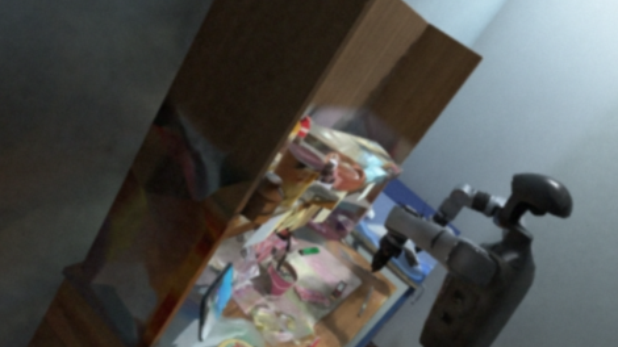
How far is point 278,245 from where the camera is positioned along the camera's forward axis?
1189 millimetres

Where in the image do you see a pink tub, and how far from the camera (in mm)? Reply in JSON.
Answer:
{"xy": [276, 289], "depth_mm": 1058}

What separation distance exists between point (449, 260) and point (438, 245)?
39mm

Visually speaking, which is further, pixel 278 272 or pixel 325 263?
pixel 325 263

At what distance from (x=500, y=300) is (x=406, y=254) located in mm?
342

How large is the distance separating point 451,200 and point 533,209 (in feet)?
1.26

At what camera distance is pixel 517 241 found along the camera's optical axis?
3.465 ft

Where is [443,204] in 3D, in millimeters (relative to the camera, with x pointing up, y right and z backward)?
(-93, 403, -1459)

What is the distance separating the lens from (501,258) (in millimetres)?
1028

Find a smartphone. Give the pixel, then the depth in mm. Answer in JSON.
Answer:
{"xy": [208, 317], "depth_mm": 815}

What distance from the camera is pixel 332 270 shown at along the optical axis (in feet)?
4.22

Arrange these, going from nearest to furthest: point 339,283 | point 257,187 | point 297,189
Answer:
point 257,187 < point 297,189 < point 339,283

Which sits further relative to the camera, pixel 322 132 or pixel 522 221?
pixel 522 221

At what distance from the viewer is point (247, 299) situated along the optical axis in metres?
1.01

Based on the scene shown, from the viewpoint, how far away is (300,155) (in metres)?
0.76

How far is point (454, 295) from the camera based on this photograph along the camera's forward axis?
1079 mm

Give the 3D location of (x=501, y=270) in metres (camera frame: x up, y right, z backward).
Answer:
(-0.202, 0.401, -1.009)

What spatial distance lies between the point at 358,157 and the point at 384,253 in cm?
30.5

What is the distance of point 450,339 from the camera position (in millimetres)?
1070
